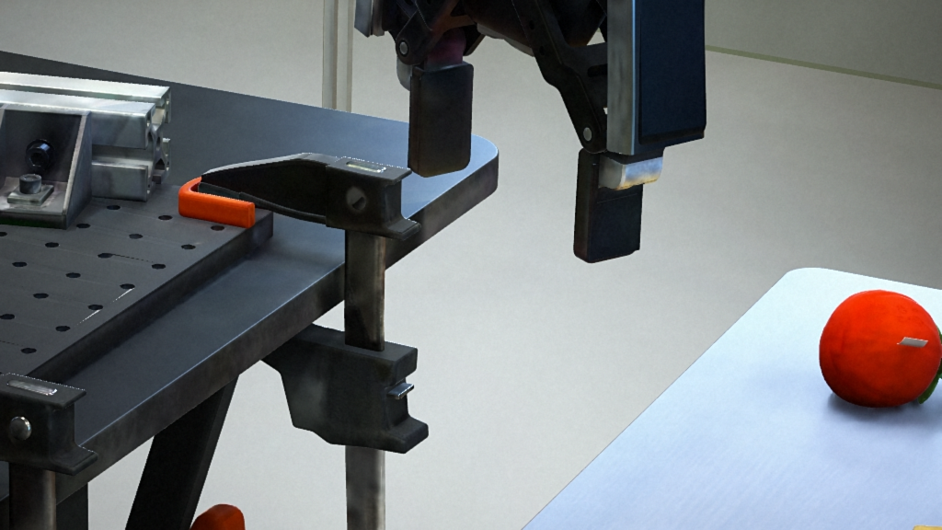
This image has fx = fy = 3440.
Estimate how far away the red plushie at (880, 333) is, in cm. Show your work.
True size ≈ 5.1 cm
Edge pixels: (880, 288), (880, 407)
Size in the image = 407 − 288 = 119 px
Distance = focal length × true size / size in the image = 3440 × 5.1 / 119 = 147.4 cm
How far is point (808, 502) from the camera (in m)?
1.39
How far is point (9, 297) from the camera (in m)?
1.36
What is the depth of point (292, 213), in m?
1.44
